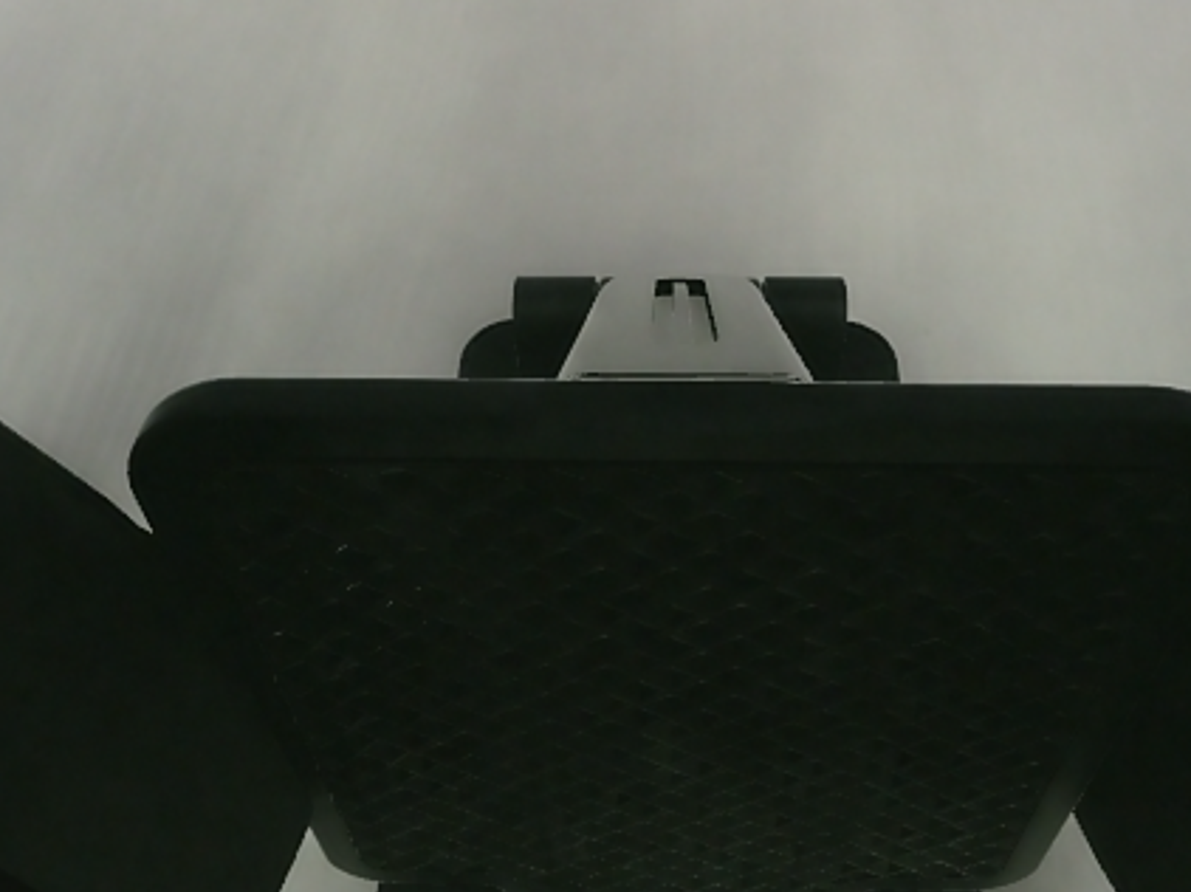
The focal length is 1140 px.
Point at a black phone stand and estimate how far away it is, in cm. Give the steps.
Pixel: (520, 591)
Opposite edges: (215, 621), (1187, 621)
Size in pixels = 1187 - 215 = 972 px
True size ≈ 6.7 cm
Depth = focal length · true size / size in pixels = 1140 · 6.7 / 972 = 7.9 cm
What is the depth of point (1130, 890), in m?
0.09
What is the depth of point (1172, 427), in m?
0.06
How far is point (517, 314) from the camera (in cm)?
16.3
